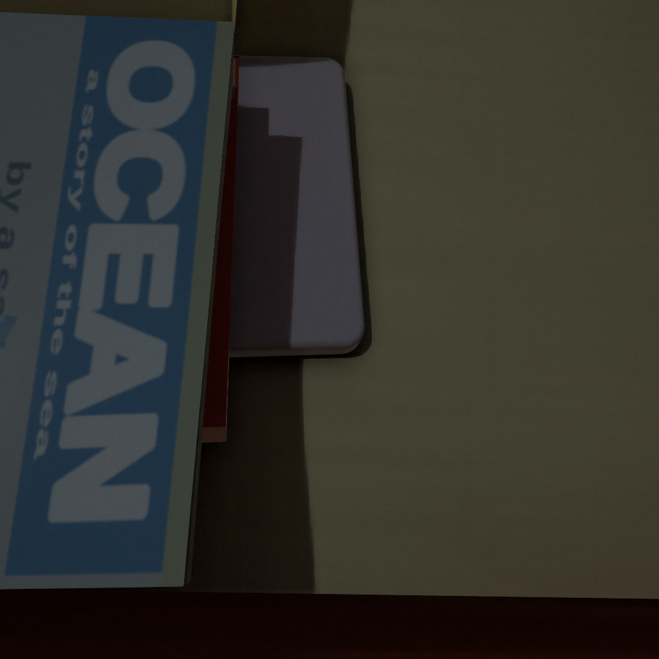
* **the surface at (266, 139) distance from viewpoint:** 18.6 centimeters
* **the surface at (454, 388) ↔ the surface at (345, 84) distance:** 8.4 centimeters
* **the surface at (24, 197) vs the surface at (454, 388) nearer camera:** the surface at (24, 197)
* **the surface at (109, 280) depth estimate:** 13.0 centimeters
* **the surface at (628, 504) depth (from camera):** 17.9 centimeters
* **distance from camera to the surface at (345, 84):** 20.3 centimeters
